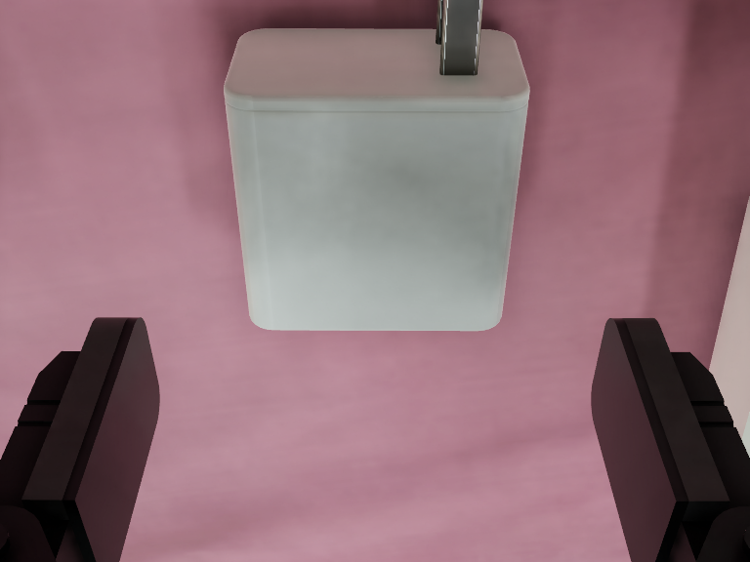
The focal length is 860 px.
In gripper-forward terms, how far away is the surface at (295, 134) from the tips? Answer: About 0.8 in.
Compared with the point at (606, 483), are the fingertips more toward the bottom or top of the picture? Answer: Top.
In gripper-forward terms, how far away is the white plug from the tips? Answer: About 0.8 in.
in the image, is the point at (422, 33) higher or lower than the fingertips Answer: Higher.
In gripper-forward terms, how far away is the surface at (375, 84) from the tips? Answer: About 1.0 in.
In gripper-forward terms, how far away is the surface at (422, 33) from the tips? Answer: About 1.8 in.
